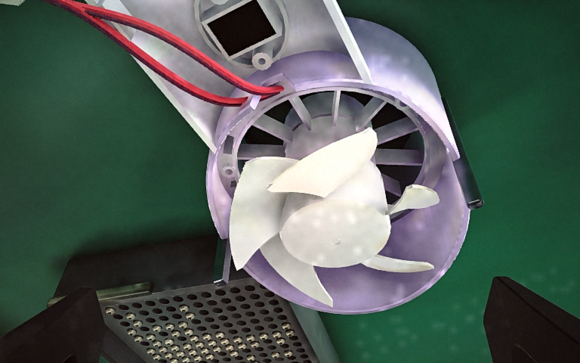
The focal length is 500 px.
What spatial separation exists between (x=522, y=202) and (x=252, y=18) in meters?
0.119

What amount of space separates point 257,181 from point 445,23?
0.205 ft

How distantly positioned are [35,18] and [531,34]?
126mm

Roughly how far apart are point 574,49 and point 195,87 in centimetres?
9.9

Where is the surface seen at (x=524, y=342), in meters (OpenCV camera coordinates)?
(0.044, 0.031, 0.094)

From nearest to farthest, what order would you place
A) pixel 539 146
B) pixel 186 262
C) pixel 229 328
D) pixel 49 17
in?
1. pixel 49 17
2. pixel 539 146
3. pixel 186 262
4. pixel 229 328

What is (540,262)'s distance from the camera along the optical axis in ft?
0.641

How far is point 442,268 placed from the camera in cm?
12.3

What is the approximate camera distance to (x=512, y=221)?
17.8cm

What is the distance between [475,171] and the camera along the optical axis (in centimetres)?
16.1

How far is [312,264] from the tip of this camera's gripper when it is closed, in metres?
0.012

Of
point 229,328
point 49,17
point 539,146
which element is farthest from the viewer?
point 229,328

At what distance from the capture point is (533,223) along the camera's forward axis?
179 mm

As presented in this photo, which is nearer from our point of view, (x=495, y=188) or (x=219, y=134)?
(x=219, y=134)

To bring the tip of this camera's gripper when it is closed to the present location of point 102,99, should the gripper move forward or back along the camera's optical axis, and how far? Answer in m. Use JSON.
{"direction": "forward", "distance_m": 0.029}

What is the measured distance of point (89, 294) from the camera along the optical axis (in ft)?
0.358

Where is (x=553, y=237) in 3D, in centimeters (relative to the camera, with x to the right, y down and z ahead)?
(9.8, 2.1, 18.4)

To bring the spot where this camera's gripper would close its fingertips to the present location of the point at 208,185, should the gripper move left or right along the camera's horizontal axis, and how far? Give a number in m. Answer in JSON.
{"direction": "left", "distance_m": 0.021}

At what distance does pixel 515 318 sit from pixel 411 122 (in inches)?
2.06

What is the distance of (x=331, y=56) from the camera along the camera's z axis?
110mm

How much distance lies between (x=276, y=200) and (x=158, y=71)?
0.038 meters

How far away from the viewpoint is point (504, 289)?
0.103 m

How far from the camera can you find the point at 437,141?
0.408ft

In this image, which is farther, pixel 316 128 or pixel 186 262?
pixel 186 262

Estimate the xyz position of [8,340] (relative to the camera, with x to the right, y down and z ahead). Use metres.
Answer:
(-0.049, 0.027, 0.086)

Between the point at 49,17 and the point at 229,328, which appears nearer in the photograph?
the point at 49,17

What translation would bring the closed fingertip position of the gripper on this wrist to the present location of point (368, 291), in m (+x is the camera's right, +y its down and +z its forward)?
(0.021, 0.002, 0.022)
